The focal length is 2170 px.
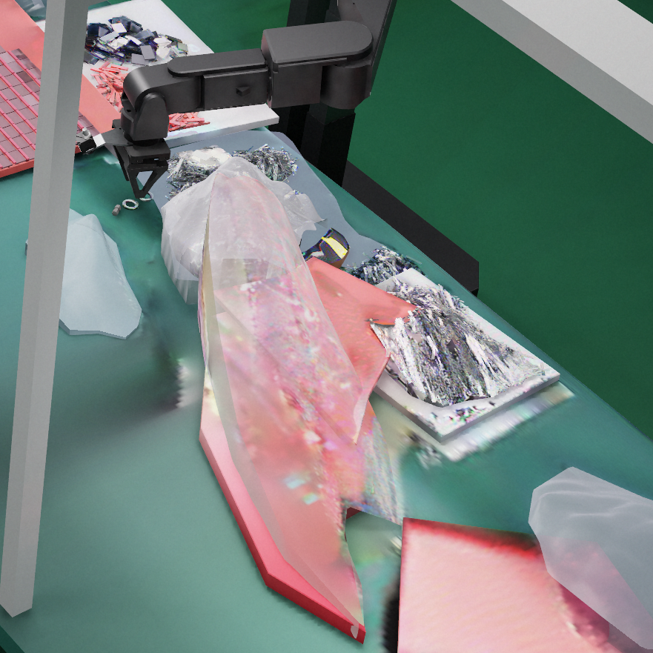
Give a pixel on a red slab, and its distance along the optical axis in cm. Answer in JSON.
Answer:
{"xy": [229, 484], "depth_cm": 295.5}

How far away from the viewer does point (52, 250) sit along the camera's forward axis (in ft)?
7.82

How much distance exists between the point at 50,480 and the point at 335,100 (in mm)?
801

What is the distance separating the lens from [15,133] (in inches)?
137.70

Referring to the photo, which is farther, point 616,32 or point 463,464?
point 463,464

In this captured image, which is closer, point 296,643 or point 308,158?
point 296,643

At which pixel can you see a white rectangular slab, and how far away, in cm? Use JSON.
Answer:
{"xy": [460, 413], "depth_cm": 315.6}

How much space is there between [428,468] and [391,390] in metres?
0.15

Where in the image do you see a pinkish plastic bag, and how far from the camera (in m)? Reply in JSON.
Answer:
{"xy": [301, 435], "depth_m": 2.999}

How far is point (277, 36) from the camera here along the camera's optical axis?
3320 mm

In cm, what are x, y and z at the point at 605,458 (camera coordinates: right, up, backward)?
(40.6, -19.2, -315.0)

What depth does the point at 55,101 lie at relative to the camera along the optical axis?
2.25 meters

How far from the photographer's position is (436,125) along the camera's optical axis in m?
5.18

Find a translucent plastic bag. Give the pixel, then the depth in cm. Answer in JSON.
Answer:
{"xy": [584, 530], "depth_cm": 296.0}

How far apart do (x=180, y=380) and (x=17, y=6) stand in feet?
3.12

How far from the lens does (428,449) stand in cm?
310.7

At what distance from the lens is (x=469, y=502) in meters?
3.04

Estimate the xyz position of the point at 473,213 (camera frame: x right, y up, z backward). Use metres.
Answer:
(0.333, 0.256, -4.924)

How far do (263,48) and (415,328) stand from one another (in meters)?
0.51

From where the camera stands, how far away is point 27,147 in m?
3.47

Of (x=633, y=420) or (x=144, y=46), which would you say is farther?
(x=633, y=420)
